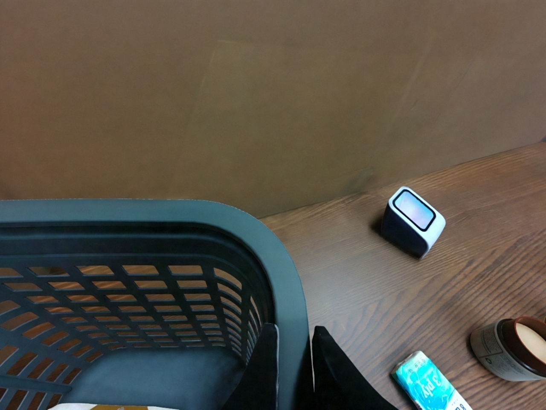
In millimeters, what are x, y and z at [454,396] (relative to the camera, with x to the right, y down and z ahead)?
(231, 244, 267)

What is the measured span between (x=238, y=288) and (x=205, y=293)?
46 millimetres

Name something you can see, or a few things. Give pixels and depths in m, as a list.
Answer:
- white electronic gadget [425,222]: 0.424 m
- jar [522,343]: 0.262 m
- grey plastic basket [108,226]: 0.145 m

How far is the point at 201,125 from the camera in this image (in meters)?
0.307

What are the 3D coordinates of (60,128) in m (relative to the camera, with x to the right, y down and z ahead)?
(-0.252, -0.090, 0.249)

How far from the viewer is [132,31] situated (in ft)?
0.704

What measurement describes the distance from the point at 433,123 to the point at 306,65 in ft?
1.180

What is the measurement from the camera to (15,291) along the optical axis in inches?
7.01

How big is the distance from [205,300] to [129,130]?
24.1 cm

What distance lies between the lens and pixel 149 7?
0.680 feet

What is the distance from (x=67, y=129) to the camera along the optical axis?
25.2 cm

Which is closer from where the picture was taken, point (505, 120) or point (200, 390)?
point (200, 390)

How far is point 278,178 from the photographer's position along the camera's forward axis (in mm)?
437

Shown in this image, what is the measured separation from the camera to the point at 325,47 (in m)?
0.286

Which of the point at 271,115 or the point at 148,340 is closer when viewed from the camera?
the point at 148,340

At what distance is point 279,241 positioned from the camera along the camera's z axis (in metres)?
0.120

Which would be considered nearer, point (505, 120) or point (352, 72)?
point (352, 72)

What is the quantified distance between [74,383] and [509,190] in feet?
3.269
